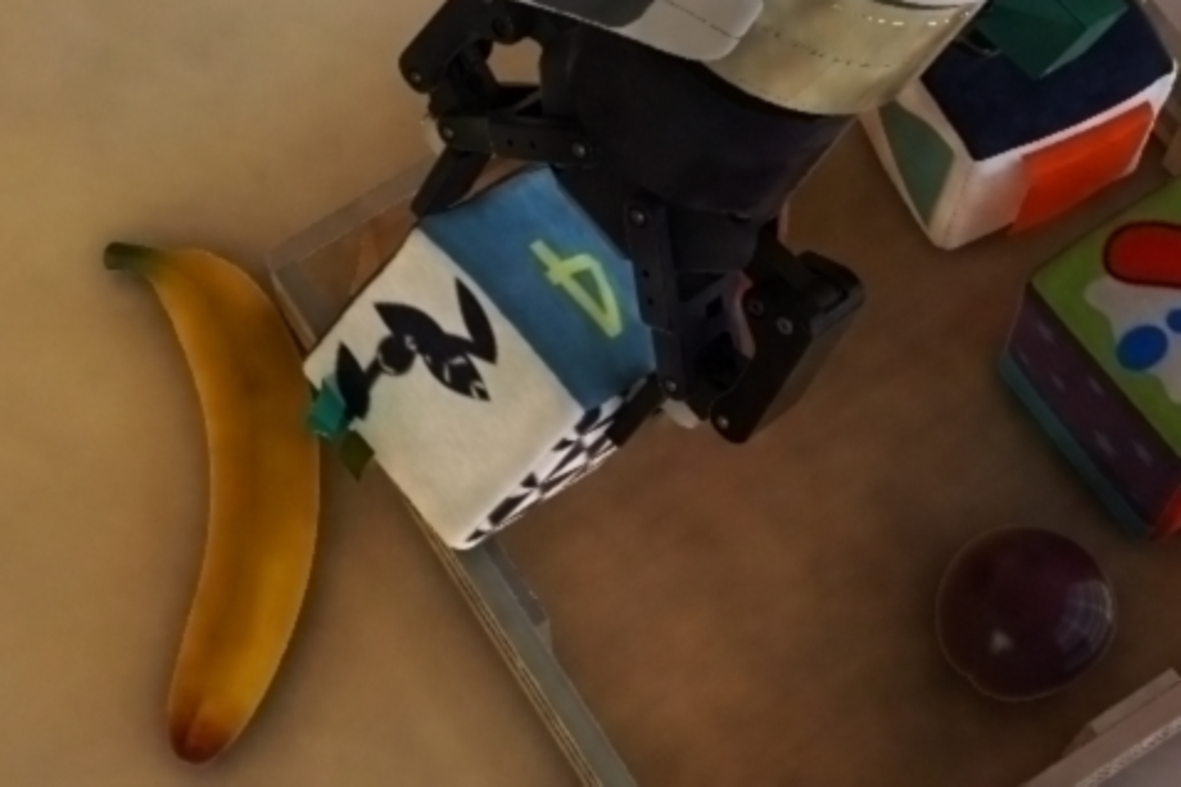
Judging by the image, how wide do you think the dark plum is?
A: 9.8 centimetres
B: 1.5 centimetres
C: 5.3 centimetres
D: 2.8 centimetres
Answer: C
